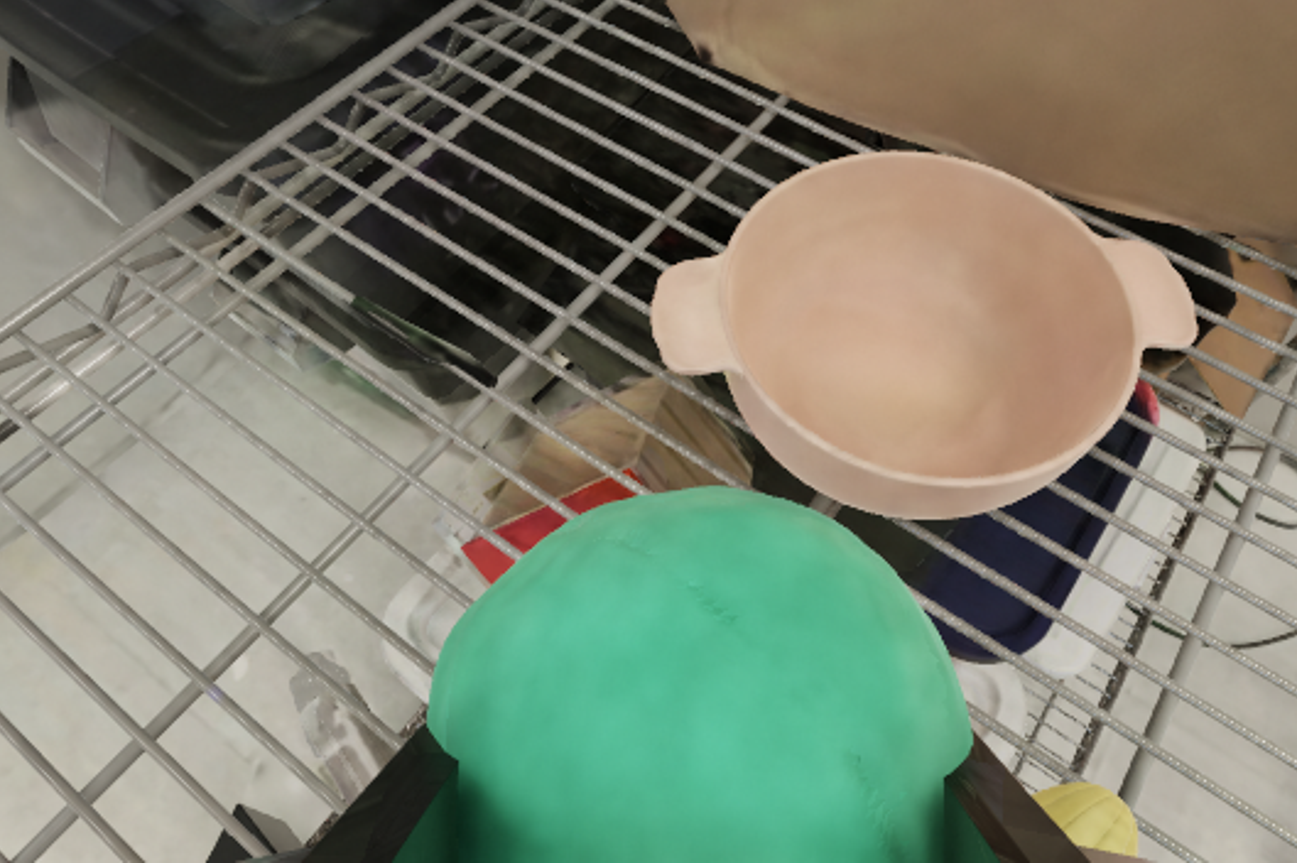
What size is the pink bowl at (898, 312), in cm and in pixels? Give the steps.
Actual size ~ 12.1 cm
Opposite edges: (782, 182), (1073, 464)
Apparent size = sqrt((1073 - 782)**2 + (464 - 182)**2) = 405 px
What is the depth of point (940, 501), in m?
0.22
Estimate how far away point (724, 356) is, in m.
0.23
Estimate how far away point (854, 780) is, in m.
0.08
